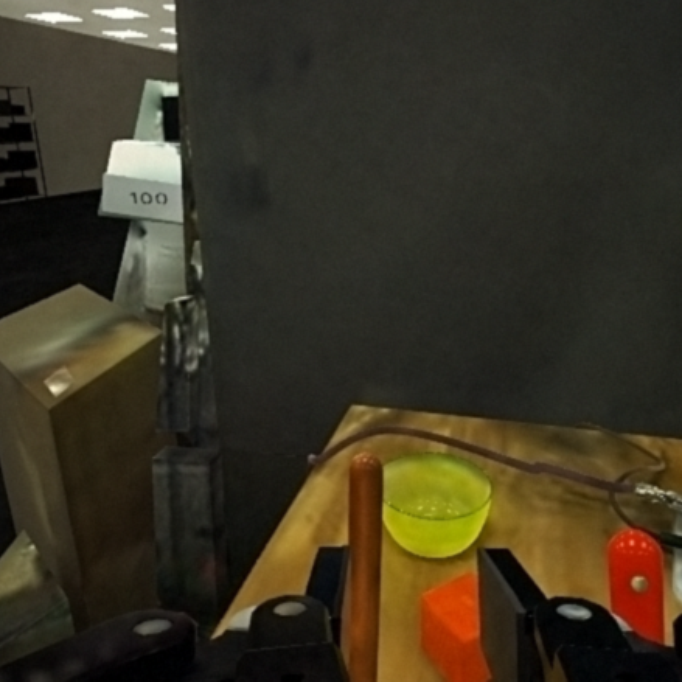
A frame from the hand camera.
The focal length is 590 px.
Q1. Next target pixel (372, 615): what gripper-frame move gets the fingertips there in centimetres? Digits only. Count right and down and forward as positive.
A1. (-0.9, 3.4, 7.8)

Q2. What distance separates pixel (659, 552) from the camera in centimetres? Digits only.
A2. 20.5

Q3. How far ahead of the fingertips is pixel (381, 497), measured along the gripper's pointing direction in centimetres? Digits only.
A3. 7.7

Q4. Move the end effector until it points at pixel (381, 497) — how far in each direction, sideways and vertical in centimetres? Digits only. Count right and down as positive.
A4. (-0.6, -0.6)

Q5. Looking at the image, does pixel (659, 552) sit to the right of the end effector? Yes or no?
A5. Yes

